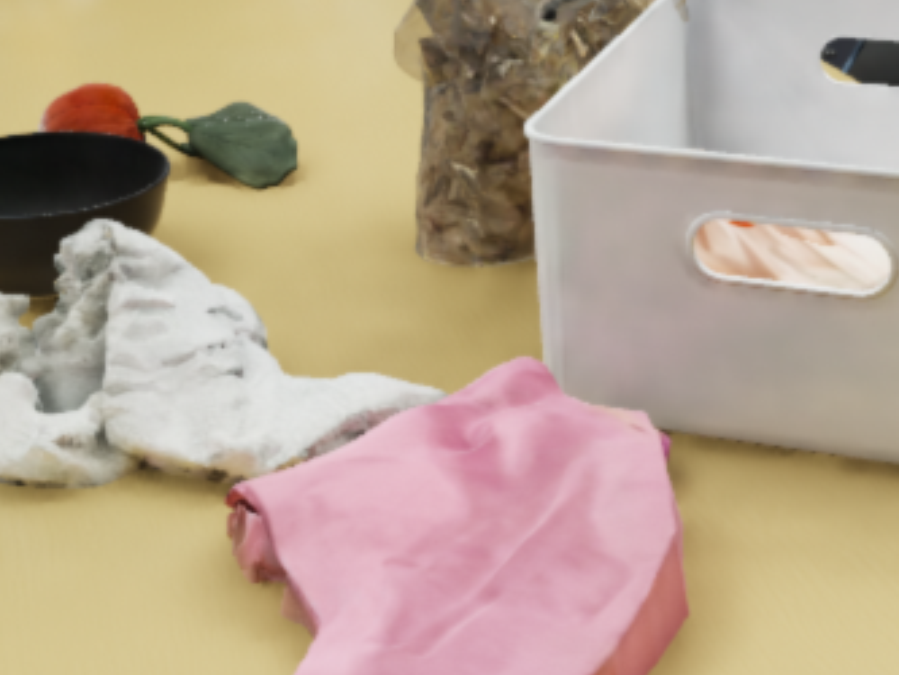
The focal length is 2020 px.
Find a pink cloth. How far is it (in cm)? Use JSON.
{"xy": [444, 565], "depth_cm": 86.4}
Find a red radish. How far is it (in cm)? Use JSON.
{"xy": [244, 133], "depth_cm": 149.1}
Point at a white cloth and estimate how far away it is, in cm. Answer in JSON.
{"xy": [130, 317], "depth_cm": 105.5}
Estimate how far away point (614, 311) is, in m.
1.048
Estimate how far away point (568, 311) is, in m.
1.059
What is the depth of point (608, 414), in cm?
95.6
